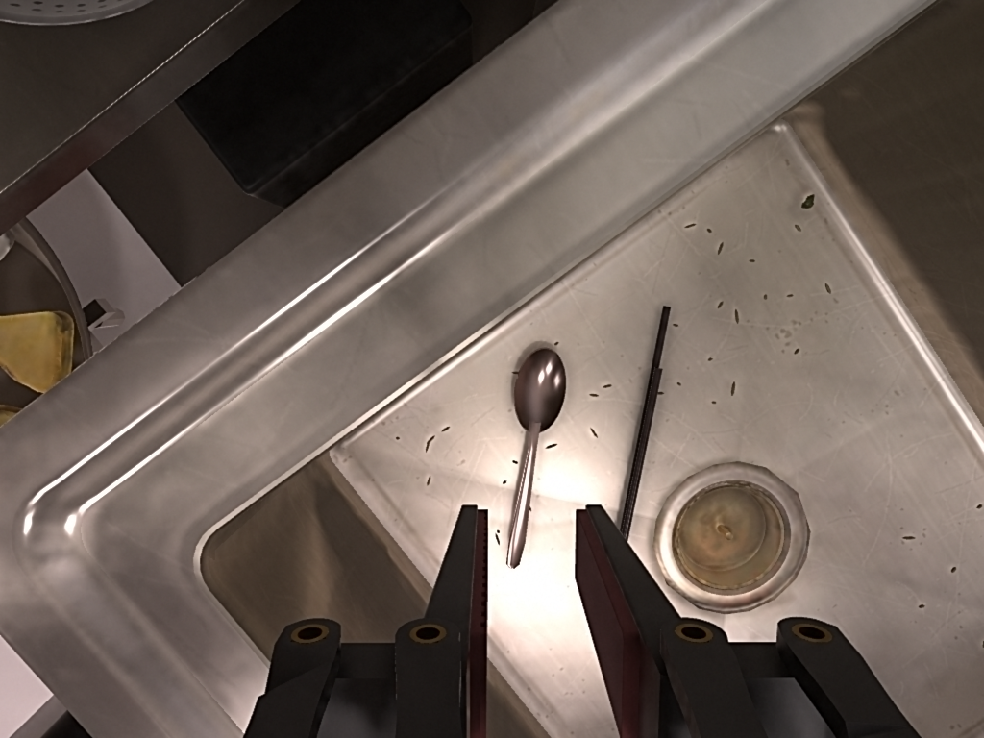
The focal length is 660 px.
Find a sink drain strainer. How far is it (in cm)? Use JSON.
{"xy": [711, 541], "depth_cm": 50.1}
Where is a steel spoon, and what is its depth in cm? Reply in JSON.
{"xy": [542, 391], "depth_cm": 45.4}
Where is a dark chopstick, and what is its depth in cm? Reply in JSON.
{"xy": [654, 381], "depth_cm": 44.6}
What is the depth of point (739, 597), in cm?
48.5
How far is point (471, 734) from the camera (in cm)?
12.1
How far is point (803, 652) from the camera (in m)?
0.103
